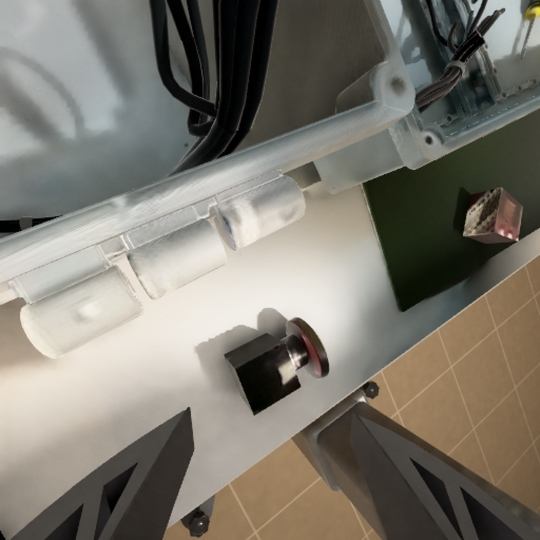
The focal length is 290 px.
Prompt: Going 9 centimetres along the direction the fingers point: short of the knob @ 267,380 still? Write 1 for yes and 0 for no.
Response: 0

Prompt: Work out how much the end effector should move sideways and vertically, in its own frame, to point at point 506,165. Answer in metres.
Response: The in-plane displacement from the gripper axis to point 506,165 amounts to 0.216 metres right and 0.075 metres up.

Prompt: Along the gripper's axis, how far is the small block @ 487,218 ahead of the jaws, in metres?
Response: Approximately 0.165 metres.

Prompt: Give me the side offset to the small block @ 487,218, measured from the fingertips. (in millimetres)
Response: 171 millimetres right to line up with the small block @ 487,218.

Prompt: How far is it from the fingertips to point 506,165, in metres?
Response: I'd put it at 0.316 metres.

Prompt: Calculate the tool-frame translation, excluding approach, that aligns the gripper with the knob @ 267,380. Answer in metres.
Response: The in-plane displacement from the gripper axis to the knob @ 267,380 amounts to 0.002 metres left and 0.036 metres down.

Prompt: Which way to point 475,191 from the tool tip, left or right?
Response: I'm going with right.

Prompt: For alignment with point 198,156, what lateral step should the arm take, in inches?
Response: It comes to 0.8 inches left.

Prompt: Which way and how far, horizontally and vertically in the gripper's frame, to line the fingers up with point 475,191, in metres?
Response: Aligning the claw with point 475,191 in the gripper frame takes 0.176 metres right and 0.053 metres up.

